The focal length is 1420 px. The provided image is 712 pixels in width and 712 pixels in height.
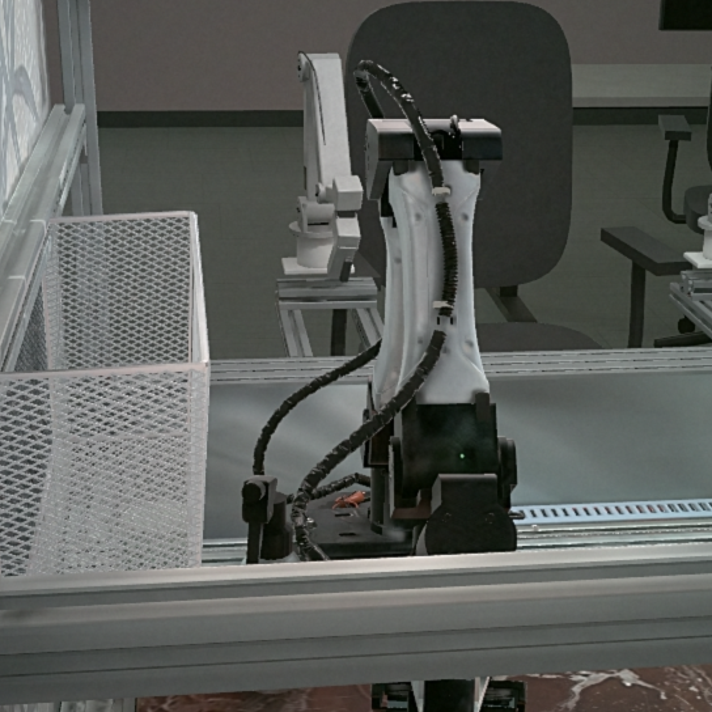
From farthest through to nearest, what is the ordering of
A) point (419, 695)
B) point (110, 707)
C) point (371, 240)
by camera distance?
point (371, 240) → point (110, 707) → point (419, 695)

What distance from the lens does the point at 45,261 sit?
3.141 feet

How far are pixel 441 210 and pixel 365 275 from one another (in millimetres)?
1440

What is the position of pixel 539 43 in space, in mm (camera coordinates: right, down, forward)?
(360, -611, 2782)

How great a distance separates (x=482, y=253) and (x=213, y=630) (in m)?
2.421

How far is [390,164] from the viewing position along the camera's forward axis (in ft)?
3.365

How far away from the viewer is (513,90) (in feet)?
9.141

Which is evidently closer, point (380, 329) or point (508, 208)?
point (380, 329)

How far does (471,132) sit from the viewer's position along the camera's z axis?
102.5cm

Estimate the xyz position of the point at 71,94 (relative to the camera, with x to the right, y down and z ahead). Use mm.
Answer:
(-276, -253, 1379)

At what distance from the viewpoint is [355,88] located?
271.4cm

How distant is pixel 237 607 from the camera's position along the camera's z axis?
1.463 feet

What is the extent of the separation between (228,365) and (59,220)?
817 millimetres

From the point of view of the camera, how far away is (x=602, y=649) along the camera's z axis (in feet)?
1.523

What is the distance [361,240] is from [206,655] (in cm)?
233.5

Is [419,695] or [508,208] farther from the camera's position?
[508,208]

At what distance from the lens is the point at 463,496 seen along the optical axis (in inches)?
35.38
